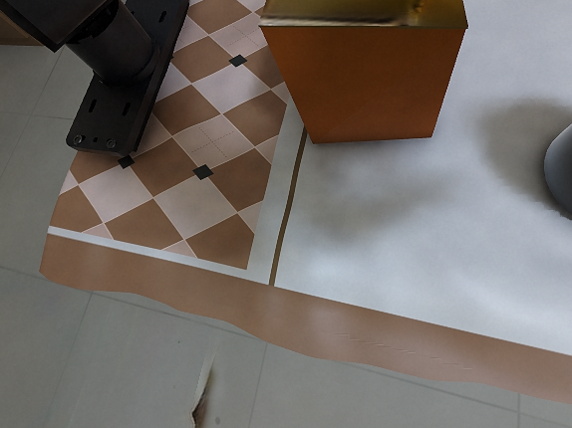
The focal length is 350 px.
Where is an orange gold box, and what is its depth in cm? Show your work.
Location: (367, 14)
Edges: (269, 47), (460, 47)
Span in pixels = 460 − 269 = 191 px
Physical span ≈ 10.3 cm
Distance = focal length × physical span ÷ span in pixels = 350 × 10.3 ÷ 191 = 18.9 cm
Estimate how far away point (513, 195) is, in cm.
24.4
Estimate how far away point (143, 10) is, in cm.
36.8
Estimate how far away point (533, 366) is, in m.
0.212
